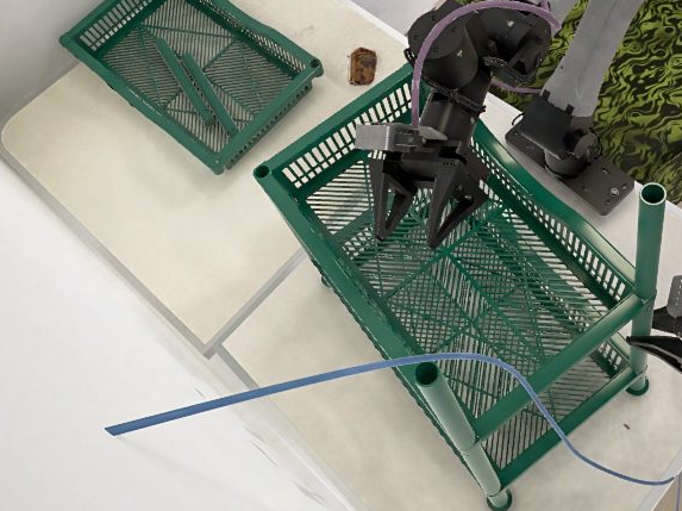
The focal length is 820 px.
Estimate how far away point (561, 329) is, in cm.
107.3
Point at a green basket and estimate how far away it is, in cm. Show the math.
Pixel: (81, 53)
Edges: (142, 115), (233, 4)
Span in the image = √((233 − 142)² + (115 − 4)²) = 144 px
Physical span ≈ 24.6 cm
Distance = focal length × physical span ÷ span in the image = 820 × 24.6 ÷ 144 = 140.1 cm
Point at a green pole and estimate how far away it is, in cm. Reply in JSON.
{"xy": [646, 236], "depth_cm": 67.8}
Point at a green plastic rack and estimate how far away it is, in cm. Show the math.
Pixel: (281, 189)
Edges: (379, 353), (542, 185)
Span in the image = √((542 − 379)² + (353 − 185)²) = 234 px
Physical span ≈ 25.1 cm
Distance = focal length × physical span ÷ span in the image = 820 × 25.1 ÷ 234 = 88.0 cm
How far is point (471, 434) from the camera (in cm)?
73.1
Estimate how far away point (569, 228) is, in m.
0.849
